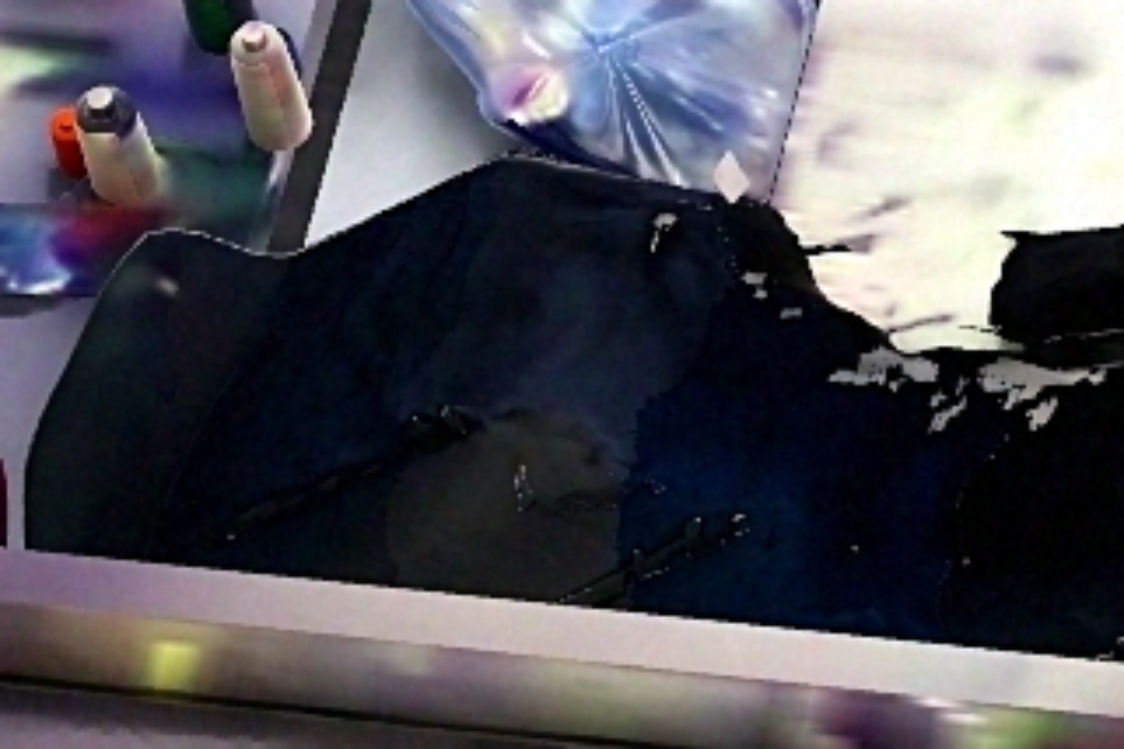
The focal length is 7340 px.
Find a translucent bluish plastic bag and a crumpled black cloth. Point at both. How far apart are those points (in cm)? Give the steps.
Translucent bluish plastic bag: pixel (639, 29), depth ≈ 421.0 cm
Crumpled black cloth: pixel (828, 449), depth ≈ 394.8 cm
Offset in the image plane ≈ 25.6 cm
Depth offset = 421.0 - 394.8 = 26.2 cm
Straight-line distance = sqrt(offset in the image plane^2 + depth offset^2) = sqrt(25.6^2 + 26.2^2) = 36.6 cm
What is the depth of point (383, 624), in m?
3.751
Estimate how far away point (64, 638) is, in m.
3.746
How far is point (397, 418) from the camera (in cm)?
395.9
